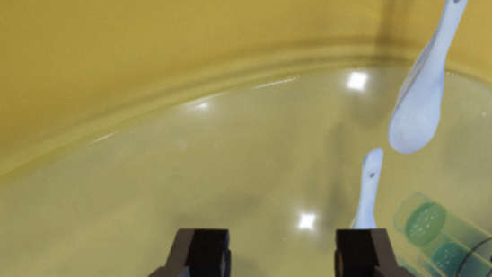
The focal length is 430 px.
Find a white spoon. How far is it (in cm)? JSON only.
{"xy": [414, 113], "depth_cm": 30.6}
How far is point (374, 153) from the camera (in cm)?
28.6
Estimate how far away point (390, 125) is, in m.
0.290
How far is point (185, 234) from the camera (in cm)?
12.4
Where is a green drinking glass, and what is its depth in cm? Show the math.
Pixel: (429, 233)
Edge pixels: (430, 264), (460, 215)
Size in the image = √((460 - 430)² + (264 - 215)²) = 57 px
True size ≈ 4.5 cm
Depth = focal length × true size / size in the image = 430 × 4.5 / 57 = 33.9 cm
